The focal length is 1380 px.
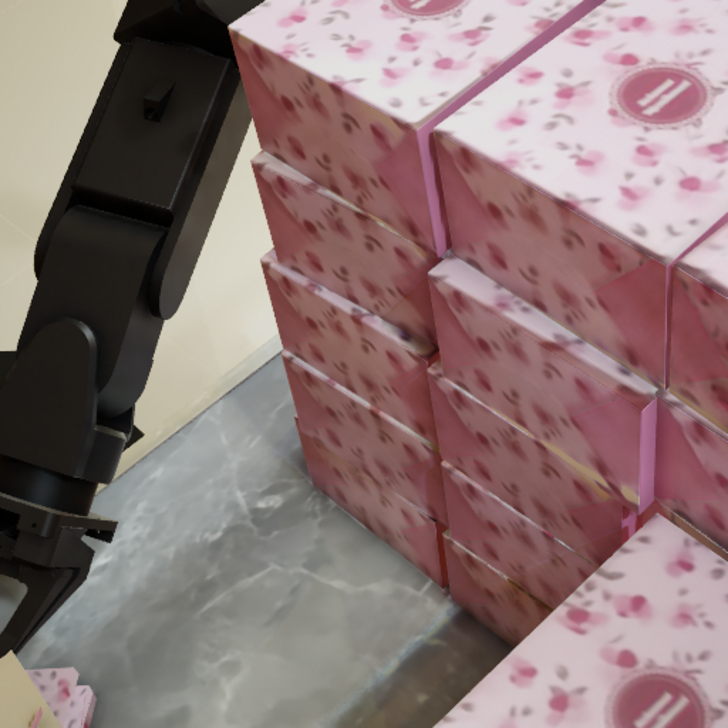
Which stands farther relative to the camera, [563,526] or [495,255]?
[563,526]

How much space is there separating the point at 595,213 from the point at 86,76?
2.05 meters

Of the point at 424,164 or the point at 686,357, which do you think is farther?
the point at 424,164

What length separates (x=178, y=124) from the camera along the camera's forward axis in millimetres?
770

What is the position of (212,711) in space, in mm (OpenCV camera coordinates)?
(-86, 198, 785)

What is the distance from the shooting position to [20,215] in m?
2.20

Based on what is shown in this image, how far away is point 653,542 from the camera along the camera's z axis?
22.60 inches

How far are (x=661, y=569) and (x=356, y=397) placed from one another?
22.5 cm

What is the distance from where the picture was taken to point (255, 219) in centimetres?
213.0

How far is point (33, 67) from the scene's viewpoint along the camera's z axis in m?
2.46

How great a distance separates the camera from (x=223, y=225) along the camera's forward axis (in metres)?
2.13

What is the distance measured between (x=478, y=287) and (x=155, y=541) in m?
0.36

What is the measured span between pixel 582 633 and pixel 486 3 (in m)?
0.27

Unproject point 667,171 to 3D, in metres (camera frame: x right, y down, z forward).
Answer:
(0.114, -0.072, 0.517)

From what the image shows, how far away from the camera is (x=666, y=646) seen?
1.781 ft

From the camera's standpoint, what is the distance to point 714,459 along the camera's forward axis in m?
0.54
